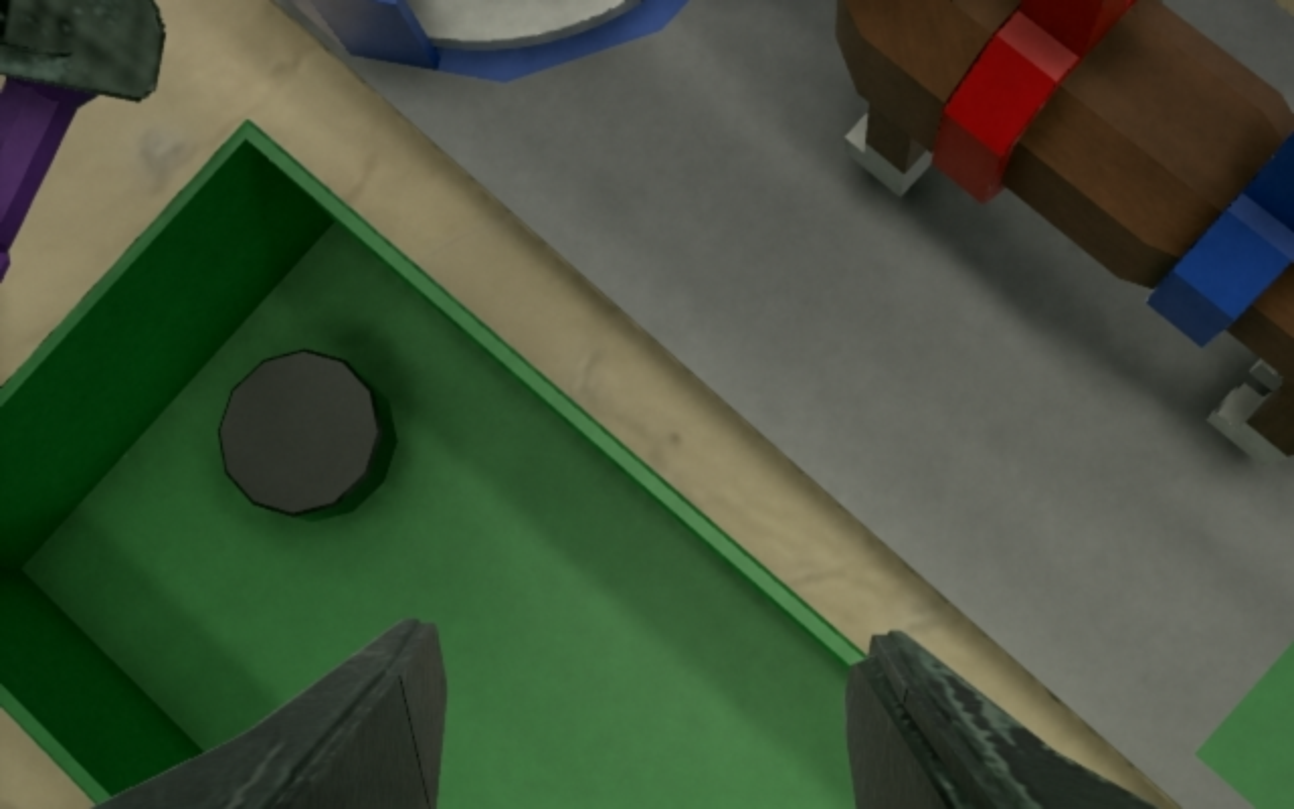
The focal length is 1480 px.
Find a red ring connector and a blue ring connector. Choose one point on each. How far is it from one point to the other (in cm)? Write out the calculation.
Red ring connector: pixel (1044, 61), depth ≈ 27.8 cm
Blue ring connector: pixel (1218, 302), depth ≈ 28.0 cm
Difference across the image ≈ 5.6 cm
Depth difference = 28.0 − 27.8 = 0.2 cm
Distance = √(difference across the image² + depth difference²) = √(5.6² + 0.2²) = 5.6 cm
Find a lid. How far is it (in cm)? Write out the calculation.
Location: (284, 433)
Edges: (226, 408), (389, 462)
Span in pixels = √((389 − 226)² + (462 − 408)²) = 172 px
Physical span ≈ 4.4 cm
Depth = focal length × physical span / span in pixels = 1480 × 4.4 / 172 = 37.9 cm
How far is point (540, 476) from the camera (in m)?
0.398
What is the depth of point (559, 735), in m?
0.385
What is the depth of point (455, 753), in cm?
38.7
